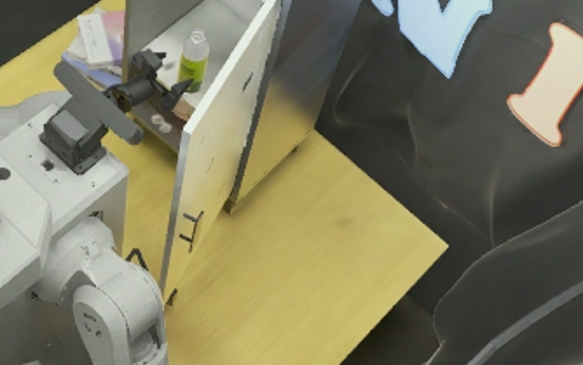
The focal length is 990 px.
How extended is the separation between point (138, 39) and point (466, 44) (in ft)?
2.512

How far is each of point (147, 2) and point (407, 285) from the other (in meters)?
0.951

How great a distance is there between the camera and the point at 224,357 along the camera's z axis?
2.325 metres

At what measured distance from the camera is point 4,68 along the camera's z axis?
2.593m

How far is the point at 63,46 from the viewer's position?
8.725ft

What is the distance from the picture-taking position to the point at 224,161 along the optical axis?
6.704 ft

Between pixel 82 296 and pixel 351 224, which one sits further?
pixel 351 224

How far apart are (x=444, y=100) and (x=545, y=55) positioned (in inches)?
12.32

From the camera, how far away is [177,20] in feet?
7.734

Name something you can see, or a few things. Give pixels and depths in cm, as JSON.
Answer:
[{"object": "clear bottle", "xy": [185, 68], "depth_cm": 217.5}]

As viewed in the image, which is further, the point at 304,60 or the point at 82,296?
the point at 304,60

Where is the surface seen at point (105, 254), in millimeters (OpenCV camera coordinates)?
(-295, 113, 1573)

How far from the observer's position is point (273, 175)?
8.467 ft

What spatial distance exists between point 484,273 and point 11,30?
170.7 cm

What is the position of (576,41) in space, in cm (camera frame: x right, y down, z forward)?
(61.5, -30.5, 214.4)

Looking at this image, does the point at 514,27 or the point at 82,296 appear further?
the point at 514,27

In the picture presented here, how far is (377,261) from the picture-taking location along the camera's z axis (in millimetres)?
2515

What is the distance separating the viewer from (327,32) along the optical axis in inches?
80.24
